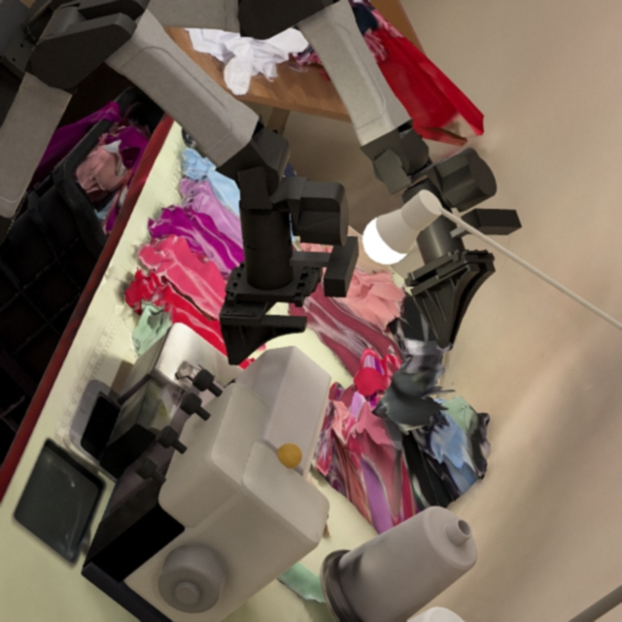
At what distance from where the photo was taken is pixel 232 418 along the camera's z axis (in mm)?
2844

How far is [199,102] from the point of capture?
2.779m

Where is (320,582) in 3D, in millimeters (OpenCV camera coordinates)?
(12, 340, 3147)

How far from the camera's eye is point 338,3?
3.234 m

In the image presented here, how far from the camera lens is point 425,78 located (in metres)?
4.106

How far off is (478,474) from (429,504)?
3.29 inches

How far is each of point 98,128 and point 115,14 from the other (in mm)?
1029

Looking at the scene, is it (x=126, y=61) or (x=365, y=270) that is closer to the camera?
(x=126, y=61)

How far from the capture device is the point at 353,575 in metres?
3.047

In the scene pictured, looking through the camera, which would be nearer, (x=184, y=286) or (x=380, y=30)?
(x=184, y=286)

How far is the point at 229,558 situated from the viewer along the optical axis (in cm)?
284.4

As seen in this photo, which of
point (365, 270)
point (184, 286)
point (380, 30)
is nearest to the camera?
point (184, 286)

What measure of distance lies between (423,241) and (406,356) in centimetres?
40.0

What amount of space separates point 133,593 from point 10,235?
982 millimetres

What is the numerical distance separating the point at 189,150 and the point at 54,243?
301 millimetres

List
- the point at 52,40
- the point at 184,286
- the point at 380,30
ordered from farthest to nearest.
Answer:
the point at 380,30
the point at 184,286
the point at 52,40

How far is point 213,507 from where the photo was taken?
9.215ft

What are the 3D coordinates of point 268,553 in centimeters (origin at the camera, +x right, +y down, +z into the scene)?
(-4.8, 27.3, 282.9)

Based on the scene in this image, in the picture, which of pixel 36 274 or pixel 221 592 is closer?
pixel 221 592

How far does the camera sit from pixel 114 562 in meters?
2.881

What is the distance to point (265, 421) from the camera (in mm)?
2884

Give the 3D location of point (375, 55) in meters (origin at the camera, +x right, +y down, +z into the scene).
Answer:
(0.103, -0.408, 4.016)

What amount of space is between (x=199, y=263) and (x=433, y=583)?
604 millimetres
